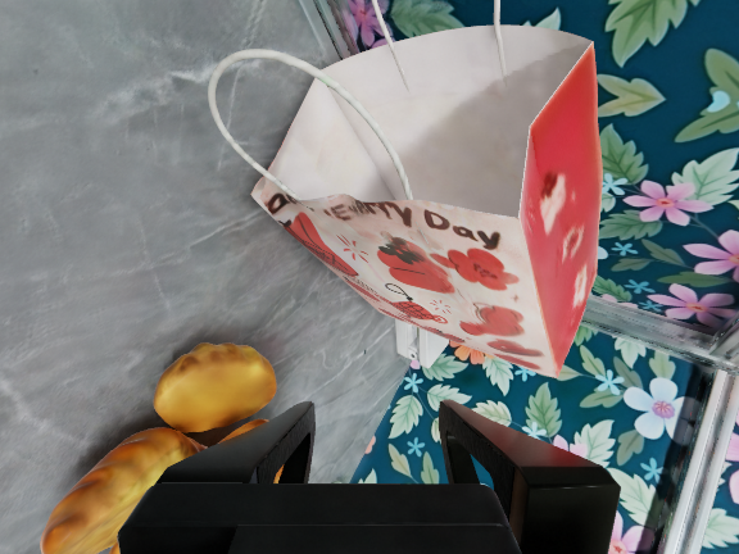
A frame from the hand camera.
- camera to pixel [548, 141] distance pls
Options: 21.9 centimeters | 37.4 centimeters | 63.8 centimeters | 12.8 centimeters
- 21.9 centimeters
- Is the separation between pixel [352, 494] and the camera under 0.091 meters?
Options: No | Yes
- Yes
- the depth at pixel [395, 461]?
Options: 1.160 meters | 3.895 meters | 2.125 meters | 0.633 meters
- 0.633 meters
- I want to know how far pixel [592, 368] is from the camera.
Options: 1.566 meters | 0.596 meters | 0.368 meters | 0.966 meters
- 0.596 meters
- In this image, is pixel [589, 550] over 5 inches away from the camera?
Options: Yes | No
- No
